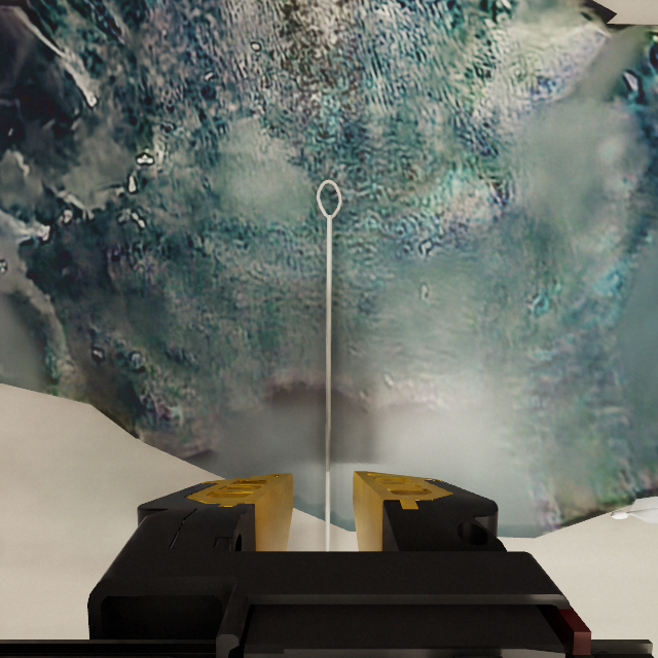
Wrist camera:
How far does pixel x=285, y=230 sit from pixel x=515, y=337?
a: 11 cm
b: 19 cm
Answer: a
Farther one, pixel x=226, y=381 or pixel x=111, y=623?
a: pixel x=111, y=623
b: pixel x=226, y=381
Answer: b
Please report the distance between the lens and pixel x=412, y=137.
a: 10 cm
b: 14 cm
c: 20 cm
Answer: b
Depth reading at pixel x=452, y=324?
a: 15 cm
b: 32 cm
Answer: a
What's the depth of pixel x=5, y=172 in this frame?
a: 14 cm
b: 2 cm
c: 3 cm
d: 7 cm
Answer: a
I'm checking: pixel x=515, y=337 further than 20 cm from the camera?
a: No
b: Yes
Answer: a
Estimate how far from the lens pixel x=285, y=230 is.
a: 6 cm
b: 14 cm
c: 9 cm
d: 22 cm
Answer: b
